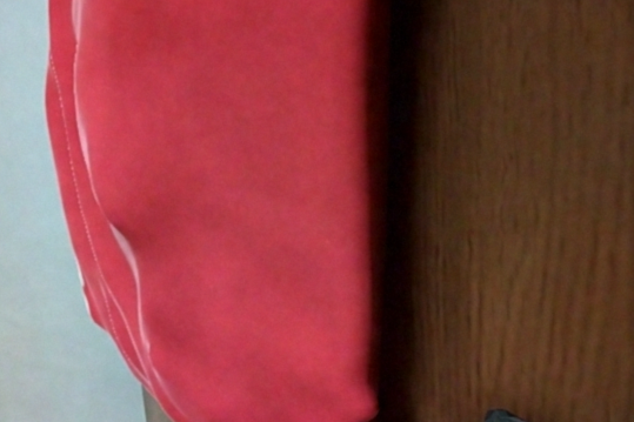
Input: How far is point x=258, y=187 beyond where the jaws currently end, along the gripper axis, in metres?
Output: approximately 0.016m
Input: Before grasping point x=405, y=22, should you move the gripper right?
Output: yep
Input: Need the vertical delta between the gripper's pointing axis and point x=258, y=187 in gripper coordinates. Report lengths in metres.
Output: 0.036m up
Input: In the image, to point at point x=405, y=22, up or down for the end effector?
Output: up
Input: how much do we shift the wrist sideways to center the fingers on point x=258, y=187
Report lengths in metres.
Output: 0.006m right
